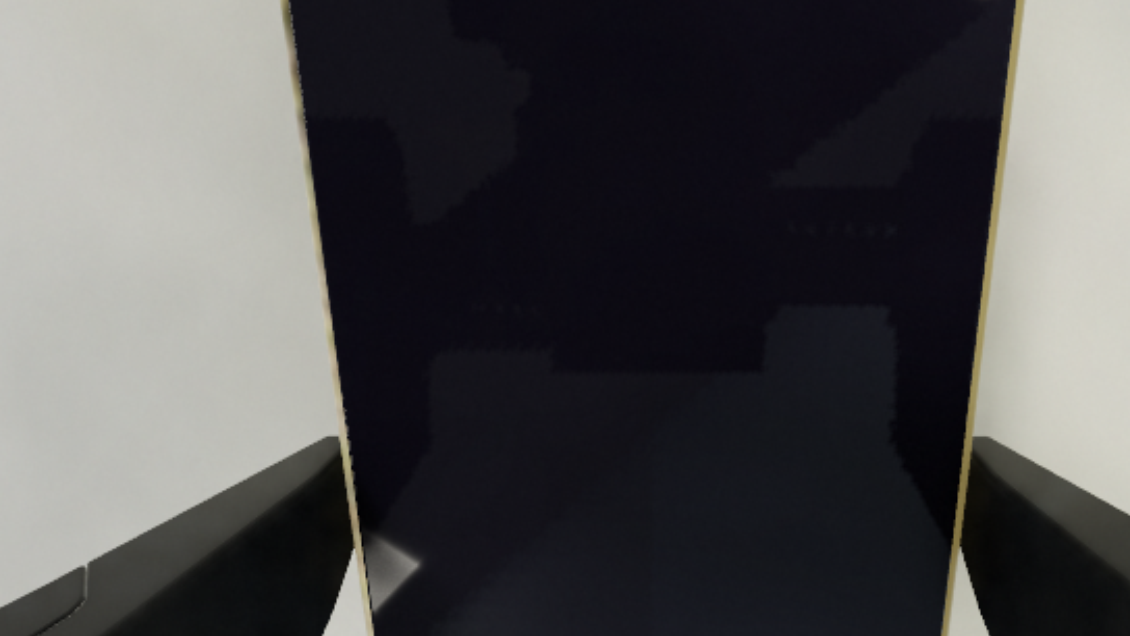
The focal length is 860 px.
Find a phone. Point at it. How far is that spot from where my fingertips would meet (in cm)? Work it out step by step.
Where the fingertips would meet: pixel (650, 475), depth ≈ 11.2 cm
Phone: pixel (572, 144), depth ≈ 8.9 cm
Ahead = object depth - fingertip depth = 8.9 - 11.2 = -2.3 cm
Right of the fingertips ≈ -0.8 cm
Down from the fingertips ≈ -4.1 cm
Straight-line distance = √(ahead² + right² + down²) = √((-2.3)² + (-0.8)² + (-4.1)²) = 4.8 cm
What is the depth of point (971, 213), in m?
0.092
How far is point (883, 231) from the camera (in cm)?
9.2
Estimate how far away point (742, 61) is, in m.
0.087
